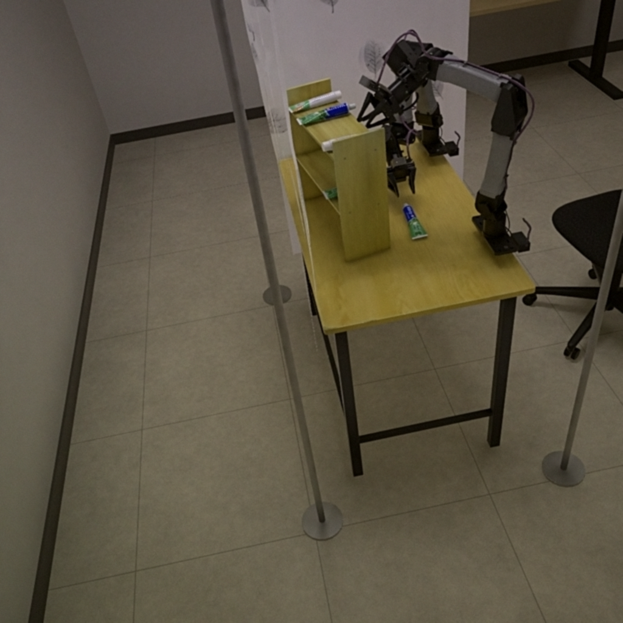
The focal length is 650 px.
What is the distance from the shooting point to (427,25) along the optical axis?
230.1cm

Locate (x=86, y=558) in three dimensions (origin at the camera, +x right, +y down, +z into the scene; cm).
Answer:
(-75.6, 83.2, 217.2)

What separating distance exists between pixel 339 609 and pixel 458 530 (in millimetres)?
459

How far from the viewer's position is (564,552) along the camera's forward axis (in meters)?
1.99

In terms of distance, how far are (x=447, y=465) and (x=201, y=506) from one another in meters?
0.88

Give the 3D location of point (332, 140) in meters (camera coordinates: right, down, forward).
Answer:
(0.057, -0.467, 1.768)

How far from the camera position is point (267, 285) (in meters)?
3.17

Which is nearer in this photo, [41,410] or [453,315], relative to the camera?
[41,410]

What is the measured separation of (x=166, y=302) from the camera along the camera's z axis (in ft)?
10.39

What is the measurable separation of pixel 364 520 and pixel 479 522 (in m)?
0.37

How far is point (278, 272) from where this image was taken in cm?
323.4

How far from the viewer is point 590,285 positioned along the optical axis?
9.472 feet

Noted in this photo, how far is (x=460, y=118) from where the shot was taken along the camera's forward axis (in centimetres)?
255.3

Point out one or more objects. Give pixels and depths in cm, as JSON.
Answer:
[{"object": "toothpaste tube", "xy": [418, 231], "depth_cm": 202.4}]

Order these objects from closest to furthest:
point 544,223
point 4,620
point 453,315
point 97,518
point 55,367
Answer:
point 4,620 → point 97,518 → point 55,367 → point 453,315 → point 544,223

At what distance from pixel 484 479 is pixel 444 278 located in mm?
789

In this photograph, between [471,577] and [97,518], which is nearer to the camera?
[471,577]

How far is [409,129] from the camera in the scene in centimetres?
212.2
